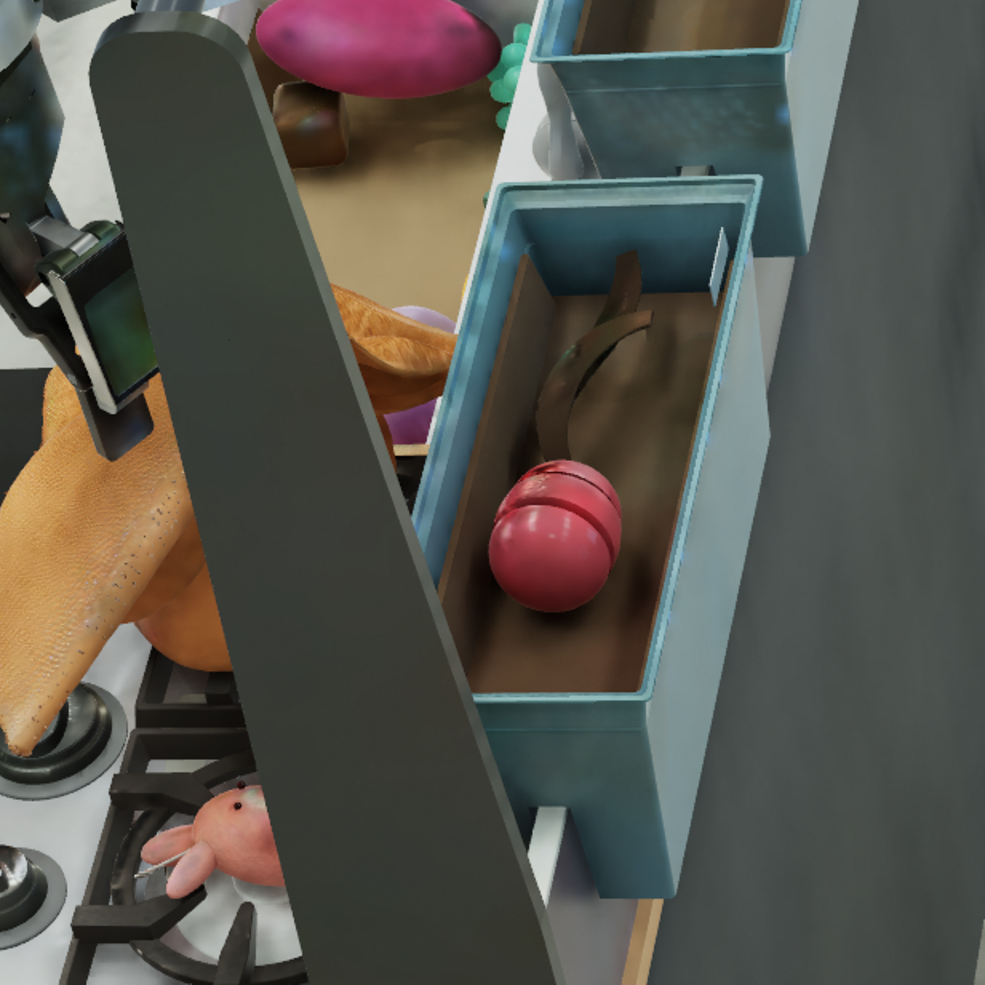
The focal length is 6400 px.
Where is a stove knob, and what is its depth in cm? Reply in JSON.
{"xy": [5, 881], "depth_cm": 235.3}
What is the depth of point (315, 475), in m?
2.037
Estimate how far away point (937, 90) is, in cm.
290.1
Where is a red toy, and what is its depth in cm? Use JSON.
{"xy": [566, 499], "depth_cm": 223.6}
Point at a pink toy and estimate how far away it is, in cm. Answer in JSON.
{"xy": [435, 32], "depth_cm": 275.5}
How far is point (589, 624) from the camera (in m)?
2.251
